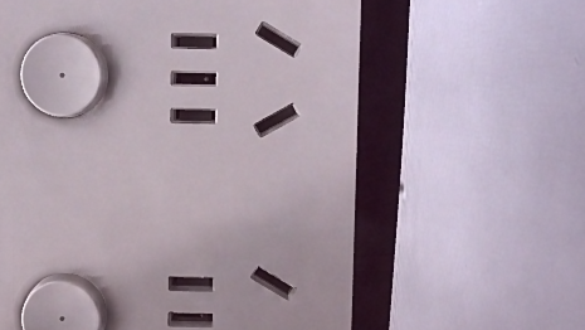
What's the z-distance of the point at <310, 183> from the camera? approximately 12.7 cm
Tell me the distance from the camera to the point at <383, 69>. approximately 133.3 cm
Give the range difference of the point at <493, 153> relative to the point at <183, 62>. approximately 14.8 cm
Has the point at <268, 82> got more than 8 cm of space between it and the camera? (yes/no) yes
